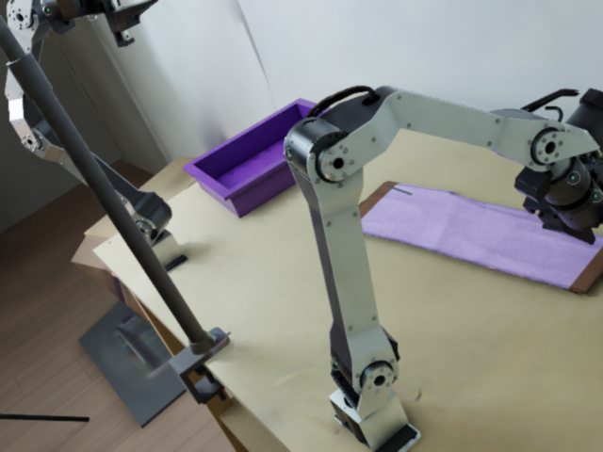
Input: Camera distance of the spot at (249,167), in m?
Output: 1.61 m, roughly.
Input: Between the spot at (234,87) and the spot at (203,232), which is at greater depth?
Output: Probably the spot at (234,87).
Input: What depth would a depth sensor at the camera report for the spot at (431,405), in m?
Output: I'd say 0.82 m.
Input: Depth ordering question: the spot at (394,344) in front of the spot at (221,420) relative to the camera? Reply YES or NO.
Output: YES
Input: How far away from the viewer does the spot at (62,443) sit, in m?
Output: It's 2.27 m away.
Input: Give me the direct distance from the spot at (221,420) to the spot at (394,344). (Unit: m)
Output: Around 1.17 m.
